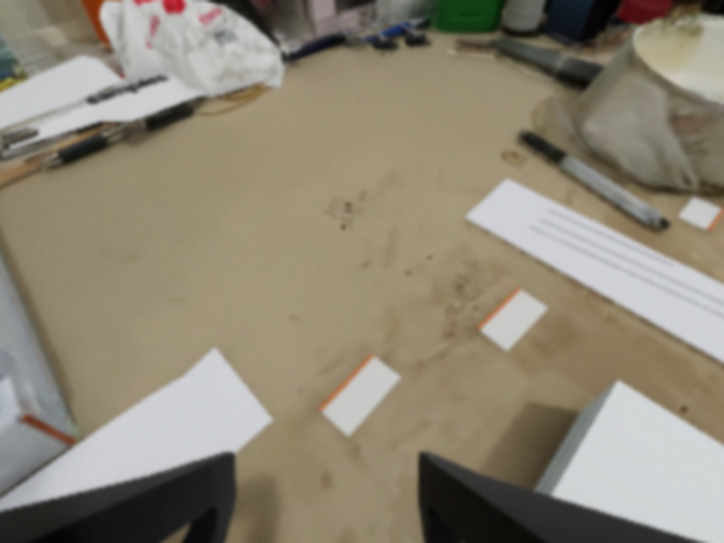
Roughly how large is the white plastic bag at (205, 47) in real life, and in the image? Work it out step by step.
Physical span ≈ 16.7 cm
Opposite edges: (104, 29), (281, 62)
Apparent span = √((281 - 104)² + (62 - 29)²) = 180 px
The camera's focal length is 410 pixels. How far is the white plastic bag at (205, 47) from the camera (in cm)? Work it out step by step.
Depth = focal length · physical span / apparent span = 410 · 16.7 / 180 = 38.0 cm
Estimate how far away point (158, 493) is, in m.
0.07
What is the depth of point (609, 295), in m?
0.23
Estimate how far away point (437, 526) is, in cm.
9.3
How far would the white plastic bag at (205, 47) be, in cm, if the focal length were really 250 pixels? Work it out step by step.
Depth = focal length · physical span / apparent span = 250 · 16.7 / 180 = 23.2 cm
